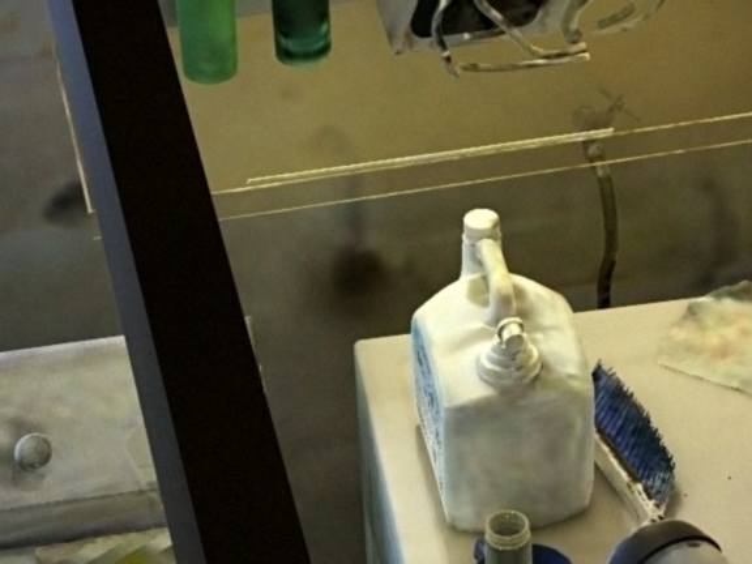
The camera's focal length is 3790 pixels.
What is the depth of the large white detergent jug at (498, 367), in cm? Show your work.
Physical size ≈ 29.4 cm
Edges: (473, 250), (533, 527)
Size in the image = √((533 − 473)² + (527 − 250)²) = 283 px
Depth = focal length × physical size ÷ size in the image = 3790 × 29.4 ÷ 283 = 393.7 cm
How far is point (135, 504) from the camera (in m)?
4.068
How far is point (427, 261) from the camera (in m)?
4.505
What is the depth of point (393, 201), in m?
4.440
